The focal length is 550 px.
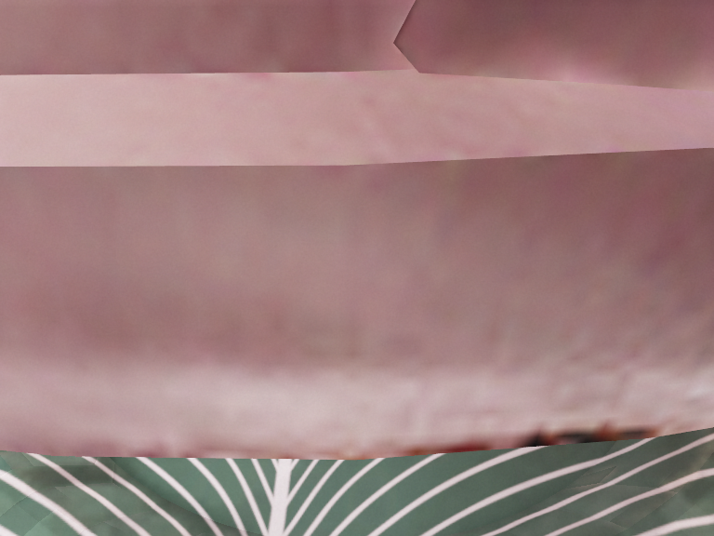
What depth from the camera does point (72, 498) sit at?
129mm

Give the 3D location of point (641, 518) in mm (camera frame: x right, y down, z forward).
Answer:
(64, 56, 122)

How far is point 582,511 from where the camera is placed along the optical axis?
0.14 metres

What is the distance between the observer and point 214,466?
0.16 m

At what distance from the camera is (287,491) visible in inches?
5.94

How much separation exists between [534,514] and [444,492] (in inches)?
0.93

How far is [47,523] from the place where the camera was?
0.392 ft

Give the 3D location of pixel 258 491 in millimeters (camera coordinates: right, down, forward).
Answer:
(-27, 62, 151)

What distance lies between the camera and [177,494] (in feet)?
0.49

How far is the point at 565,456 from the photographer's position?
0.16 metres

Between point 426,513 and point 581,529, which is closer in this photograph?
point 581,529

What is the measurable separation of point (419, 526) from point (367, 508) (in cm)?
1.4

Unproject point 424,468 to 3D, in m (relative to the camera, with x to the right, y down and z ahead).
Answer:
(0.019, 0.058, 0.157)

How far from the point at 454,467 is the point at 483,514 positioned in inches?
0.60

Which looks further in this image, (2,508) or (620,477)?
(620,477)

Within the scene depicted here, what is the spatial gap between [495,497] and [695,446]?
53 millimetres

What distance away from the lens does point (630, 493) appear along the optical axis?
134mm

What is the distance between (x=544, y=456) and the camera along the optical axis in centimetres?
16.0

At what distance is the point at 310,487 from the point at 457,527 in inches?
1.62

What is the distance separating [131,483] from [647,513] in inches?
5.13

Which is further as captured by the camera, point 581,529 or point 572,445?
point 572,445
